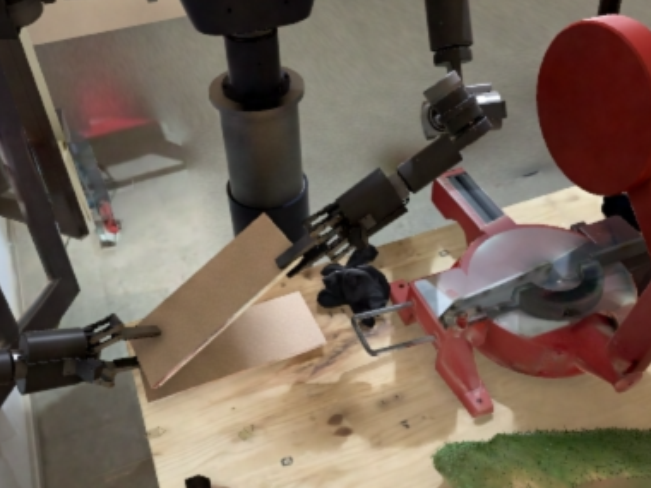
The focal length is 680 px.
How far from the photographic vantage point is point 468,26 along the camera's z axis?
1282mm

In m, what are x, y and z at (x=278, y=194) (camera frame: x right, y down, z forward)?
(-0.097, -0.102, 1.426)

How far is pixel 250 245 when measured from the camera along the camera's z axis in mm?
1079

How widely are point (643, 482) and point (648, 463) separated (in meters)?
0.026

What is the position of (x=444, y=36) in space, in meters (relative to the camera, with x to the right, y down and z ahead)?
(0.221, -0.383, 1.276)

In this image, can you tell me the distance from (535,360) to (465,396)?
121 millimetres

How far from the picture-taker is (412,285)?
1117 millimetres

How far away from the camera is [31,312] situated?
1460 millimetres

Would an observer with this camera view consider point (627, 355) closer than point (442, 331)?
Yes

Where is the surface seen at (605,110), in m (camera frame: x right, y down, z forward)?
(0.370, -0.176, 0.907)

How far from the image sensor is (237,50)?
124.3 centimetres

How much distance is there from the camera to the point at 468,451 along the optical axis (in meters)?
0.896

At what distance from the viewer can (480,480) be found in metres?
0.886

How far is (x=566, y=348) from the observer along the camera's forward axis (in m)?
1.016

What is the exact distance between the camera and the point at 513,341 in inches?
40.87

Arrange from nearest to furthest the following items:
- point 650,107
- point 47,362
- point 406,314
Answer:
1. point 650,107
2. point 47,362
3. point 406,314

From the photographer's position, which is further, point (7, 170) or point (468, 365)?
point (7, 170)

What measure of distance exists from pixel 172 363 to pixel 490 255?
55.2 centimetres

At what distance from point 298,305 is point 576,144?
518 millimetres

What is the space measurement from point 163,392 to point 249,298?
0.680ft

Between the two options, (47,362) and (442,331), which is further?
(442,331)

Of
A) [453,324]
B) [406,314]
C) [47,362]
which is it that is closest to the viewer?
[47,362]

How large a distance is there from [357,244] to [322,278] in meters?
0.261
